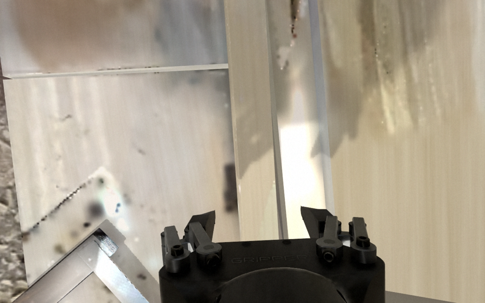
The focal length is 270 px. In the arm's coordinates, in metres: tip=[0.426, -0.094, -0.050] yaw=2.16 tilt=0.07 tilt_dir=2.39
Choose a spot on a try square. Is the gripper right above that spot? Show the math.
Try square: at (97, 261)
Where the gripper would land: (253, 200)
Offset right in the picture ~ -0.149 m
Offset up in the picture ~ -0.048 m
Picture right, in the arm's axes = (cos(yaw), sin(yaw)) = (cos(2.16), sin(2.16)) = (-0.556, 0.831)
Picture up, in the arm's axes = (-sin(yaw), cos(yaw)) = (-0.831, -0.556)
Move = offset right * picture right + offset up * picture up = -0.149 * (-0.556, 0.831) + (-0.048) * (-0.831, -0.556) = (0.123, -0.097) m
Target = tip + move = (0.426, -0.094) + (0.123, -0.097) = (0.549, -0.191) m
Distance to move = sqrt(0.123**2 + (-0.097)**2) = 0.157 m
Lined up (within 0.02 m)? 0.157 >= 0.02, so no
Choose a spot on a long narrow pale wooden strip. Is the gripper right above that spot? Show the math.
Long narrow pale wooden strip: at (247, 143)
Where the gripper would land: (253, 200)
Offset right in the picture ~ -0.003 m
Offset up in the picture ~ 0.055 m
Picture right, in the arm's axes = (cos(yaw), sin(yaw)) = (cos(2.16), sin(2.16)) = (-0.556, 0.831)
Picture up, in the arm's axes = (-sin(yaw), cos(yaw)) = (-0.831, -0.556)
Move = offset right * picture right + offset up * picture up = -0.003 * (-0.556, 0.831) + 0.055 * (-0.831, -0.556) = (-0.044, -0.033) m
Target = tip + move = (0.426, -0.094) + (-0.044, -0.033) = (0.382, -0.127) m
Distance to move = sqrt((-0.044)**2 + (-0.033)**2) = 0.055 m
Lined up (within 0.02 m)? 0.055 >= 0.02, so no
